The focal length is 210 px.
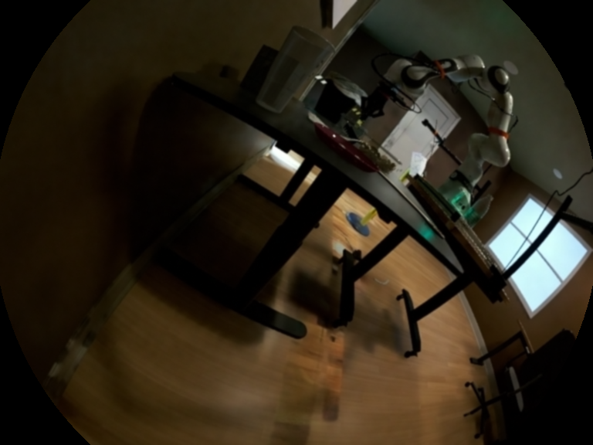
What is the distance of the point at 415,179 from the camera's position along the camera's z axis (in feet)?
3.21

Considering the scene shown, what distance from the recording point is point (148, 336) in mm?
496

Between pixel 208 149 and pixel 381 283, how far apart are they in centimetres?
150.9

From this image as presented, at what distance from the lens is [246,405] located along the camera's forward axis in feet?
1.64

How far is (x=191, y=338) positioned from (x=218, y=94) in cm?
72.5

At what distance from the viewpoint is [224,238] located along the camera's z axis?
1016 millimetres

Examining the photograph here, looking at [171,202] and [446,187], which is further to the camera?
[446,187]

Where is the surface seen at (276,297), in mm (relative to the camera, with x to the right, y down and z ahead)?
(-96, 352, 932)

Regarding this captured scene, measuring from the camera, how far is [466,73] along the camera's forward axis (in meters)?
0.48

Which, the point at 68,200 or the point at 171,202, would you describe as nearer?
the point at 68,200

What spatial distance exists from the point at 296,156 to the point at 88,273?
2.57 m

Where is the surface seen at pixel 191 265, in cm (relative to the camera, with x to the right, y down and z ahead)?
(-43.0, 17.5, 76.7)

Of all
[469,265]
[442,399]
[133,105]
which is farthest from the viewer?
[442,399]

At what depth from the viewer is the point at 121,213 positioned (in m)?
0.39

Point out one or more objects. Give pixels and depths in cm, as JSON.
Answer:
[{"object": "clear plastic box", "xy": [384, 155], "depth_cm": 66.2}, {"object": "dark red plate", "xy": [326, 137], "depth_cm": 38.1}, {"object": "translucent drinking cup", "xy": [272, 96], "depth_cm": 33.8}]

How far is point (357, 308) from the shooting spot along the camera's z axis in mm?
1179

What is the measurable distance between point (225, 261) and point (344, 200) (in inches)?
71.68

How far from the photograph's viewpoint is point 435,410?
0.77 m
